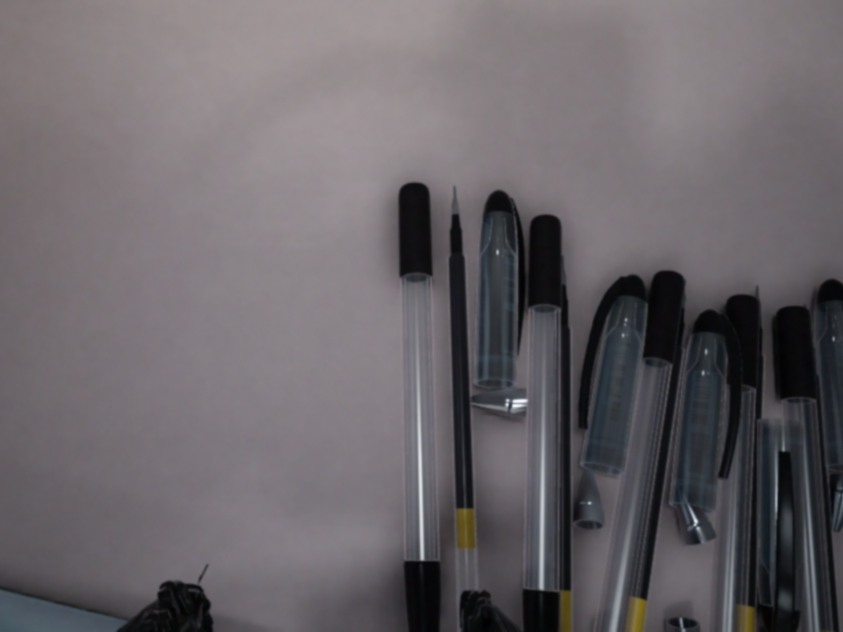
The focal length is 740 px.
1. to point at the clear pen barrel near (413,275) how must the gripper move in left right and up down
Measure in cm. Leave out the unit. Positive means right and down.
[1.6, -0.7]
2. Am I supposed to move up or down in my camera frame to point at pixel (300,80)?
up
3. What side-to-side motion aligns the claw with pixel (300,80) in cm? Leave out the unit. Count right as positive.
-1.8
4. What forward advance puts the fingertips level with the clear pen barrel near (413,275) in cm? Leave out the unit.
12.6
5. Could you tell me the side and height adjustment to line the gripper up with pixel (659,38) in cm? Leave out the unit. Count right and down as positive.
[10.5, -7.0]
6. Lateral shift needed to align the end effector with the pen cap near (607,426) in cm? Leave out the unit. Count right as positive.
6.9
7. How far do I shift left or right to line up with pixel (596,324) in cm? Leave out the unit. Count right as positive.
7.0
8. how far ahead of the gripper tips is the pen cap near (607,426) along its axis
Measure in cm. Leave out the unit.
10.5
